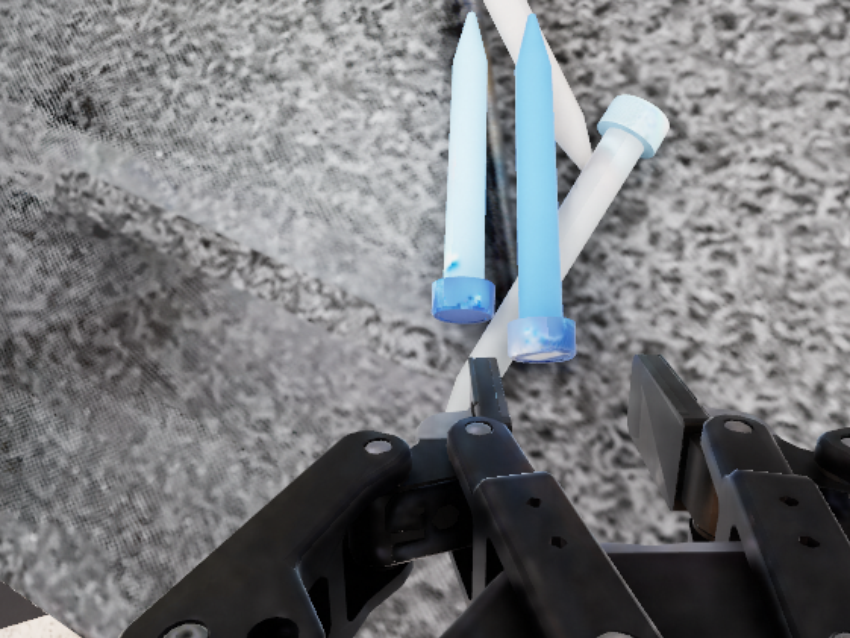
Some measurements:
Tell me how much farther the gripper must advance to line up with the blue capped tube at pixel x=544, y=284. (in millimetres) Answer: Still 50 mm.
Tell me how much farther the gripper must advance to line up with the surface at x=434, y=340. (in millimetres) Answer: Still 71 mm.
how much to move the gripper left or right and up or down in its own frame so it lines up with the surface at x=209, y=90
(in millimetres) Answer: Go 129 mm to the left and 72 mm up.
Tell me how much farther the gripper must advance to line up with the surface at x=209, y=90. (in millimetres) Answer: Still 144 mm.
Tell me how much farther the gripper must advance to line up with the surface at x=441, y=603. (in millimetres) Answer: Still 25 mm.
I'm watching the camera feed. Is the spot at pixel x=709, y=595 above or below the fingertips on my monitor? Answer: The spot at pixel x=709, y=595 appears below the fingertips in the frame.
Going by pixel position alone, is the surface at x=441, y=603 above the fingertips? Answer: No.
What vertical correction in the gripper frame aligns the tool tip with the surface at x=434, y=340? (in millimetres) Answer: It's 13 mm down.
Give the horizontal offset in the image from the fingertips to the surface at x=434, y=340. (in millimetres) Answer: About 33 mm to the left.
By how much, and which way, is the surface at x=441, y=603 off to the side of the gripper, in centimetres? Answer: 3 cm to the left, more or less.
